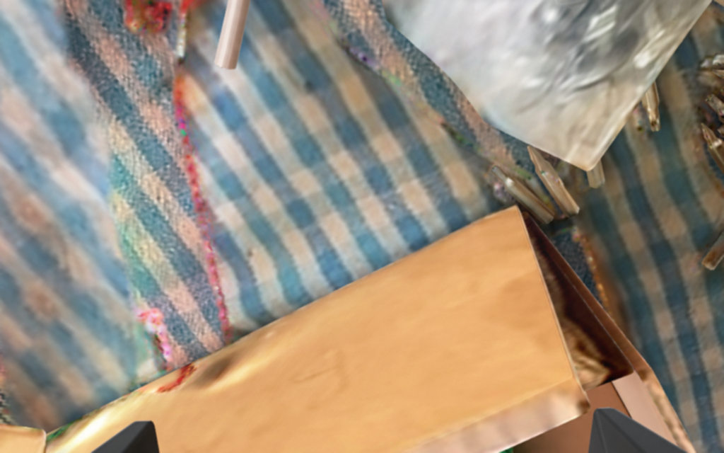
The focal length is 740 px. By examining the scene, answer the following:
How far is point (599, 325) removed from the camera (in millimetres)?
149

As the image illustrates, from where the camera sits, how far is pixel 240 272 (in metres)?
0.224

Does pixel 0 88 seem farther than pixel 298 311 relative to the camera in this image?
No

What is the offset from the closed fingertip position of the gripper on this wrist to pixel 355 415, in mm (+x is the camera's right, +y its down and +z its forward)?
(-3, 6, 43)

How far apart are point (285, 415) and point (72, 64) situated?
0.107 m

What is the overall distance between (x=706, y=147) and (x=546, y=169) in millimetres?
47

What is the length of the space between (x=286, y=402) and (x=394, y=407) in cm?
3.6

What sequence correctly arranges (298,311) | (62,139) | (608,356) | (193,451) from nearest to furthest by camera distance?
(608,356) < (193,451) < (62,139) < (298,311)

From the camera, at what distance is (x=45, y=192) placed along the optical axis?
0.692 feet

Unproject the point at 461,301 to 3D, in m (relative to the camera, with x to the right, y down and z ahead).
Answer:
(0.024, 0.018, 0.178)

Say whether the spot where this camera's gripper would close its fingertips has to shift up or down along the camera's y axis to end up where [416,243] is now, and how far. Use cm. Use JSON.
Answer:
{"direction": "up", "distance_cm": 2.9}

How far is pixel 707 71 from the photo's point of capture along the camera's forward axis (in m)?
0.200

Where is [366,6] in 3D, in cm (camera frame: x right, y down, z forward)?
(0.1, -5.6, 19.1)

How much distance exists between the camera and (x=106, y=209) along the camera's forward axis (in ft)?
0.700

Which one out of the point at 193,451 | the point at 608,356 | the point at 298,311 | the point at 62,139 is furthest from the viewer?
the point at 298,311

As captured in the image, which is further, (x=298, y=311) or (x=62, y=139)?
(x=298, y=311)

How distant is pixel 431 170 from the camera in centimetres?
21.1

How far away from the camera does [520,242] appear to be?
0.188 m

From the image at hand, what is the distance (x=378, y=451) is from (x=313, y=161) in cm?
9.2

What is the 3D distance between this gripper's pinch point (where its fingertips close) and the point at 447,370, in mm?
43

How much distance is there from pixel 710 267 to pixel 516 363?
4.17 inches

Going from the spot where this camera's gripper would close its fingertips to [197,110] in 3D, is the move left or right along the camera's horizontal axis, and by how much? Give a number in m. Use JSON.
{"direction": "left", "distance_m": 0.047}

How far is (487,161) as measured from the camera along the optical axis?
209 mm

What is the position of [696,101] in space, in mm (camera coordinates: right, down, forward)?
(91, -34, 203)

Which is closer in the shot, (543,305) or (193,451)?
(543,305)

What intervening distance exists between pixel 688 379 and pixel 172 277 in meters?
0.169

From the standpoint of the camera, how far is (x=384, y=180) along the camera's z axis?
8.38 inches
